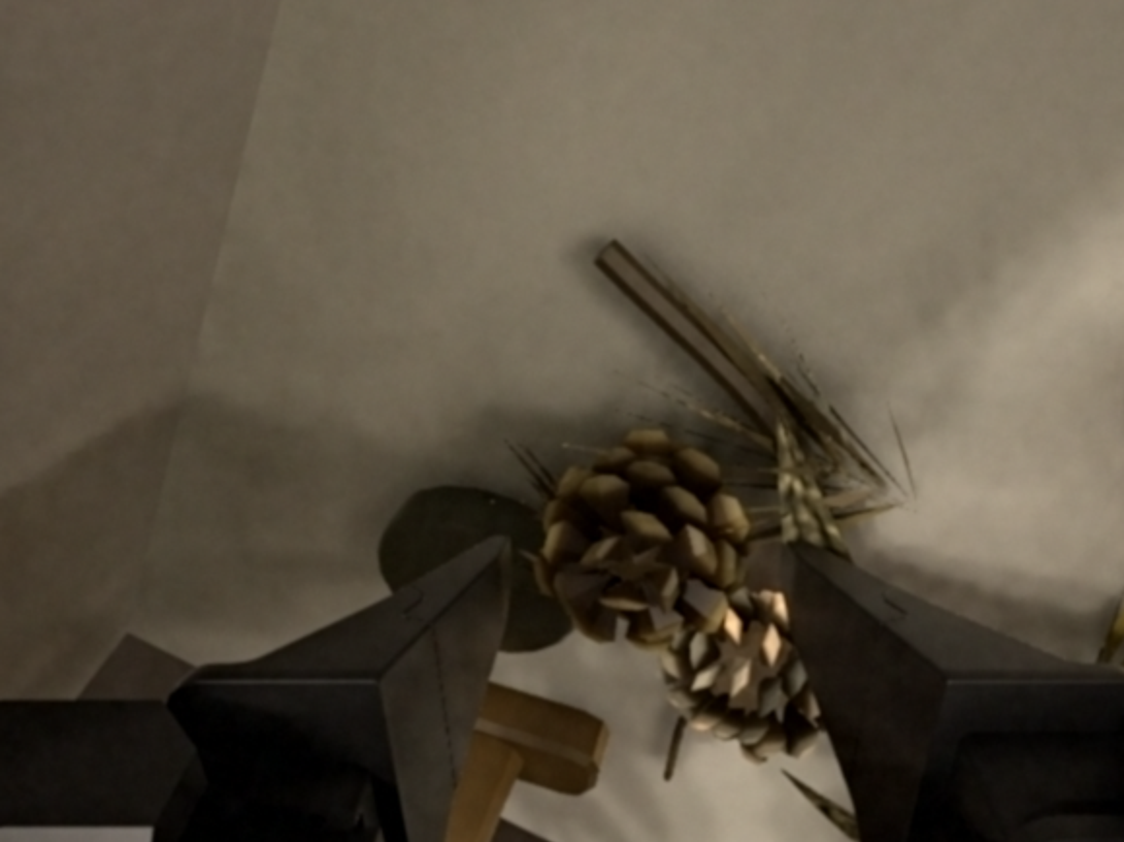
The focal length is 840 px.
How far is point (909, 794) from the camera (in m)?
0.12
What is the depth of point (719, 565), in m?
0.18
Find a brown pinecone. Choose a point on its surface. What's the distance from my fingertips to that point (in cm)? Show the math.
Where the fingertips would meet: pixel (645, 550), depth ≈ 18.4 cm
Brown pinecone: pixel (682, 536), depth ≈ 16.9 cm
Forward = object depth − fingertip depth = 16.9 − 18.4 = -1.5 cm
Right of the fingertips ≈ 0.7 cm
Down from the fingertips ≈ -0.5 cm
Total distance = √(forward² + right² + down²) = √((-1.5)² + 0.7² + (-0.5)²) = 1.7 cm
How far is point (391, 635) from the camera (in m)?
0.12
